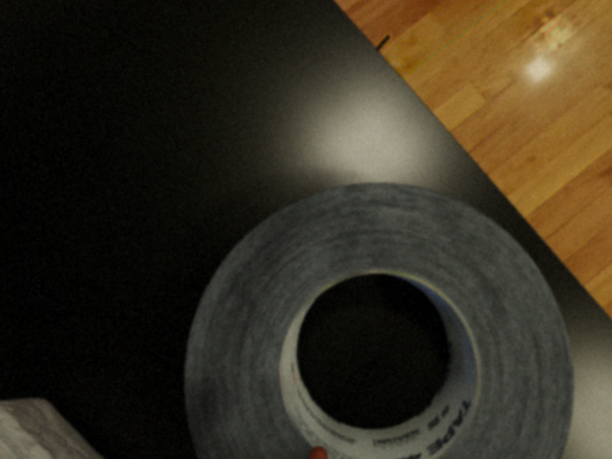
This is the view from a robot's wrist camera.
the tape roll near column 485, row 282 compared to the spot at pixel column 409, row 350, nearer ... the tape roll near column 485, row 282
the spot at pixel column 534, row 353 depth ... 17 cm
closer: the spot at pixel column 255, row 416 or the spot at pixel column 121, row 386 ... the spot at pixel column 255, row 416
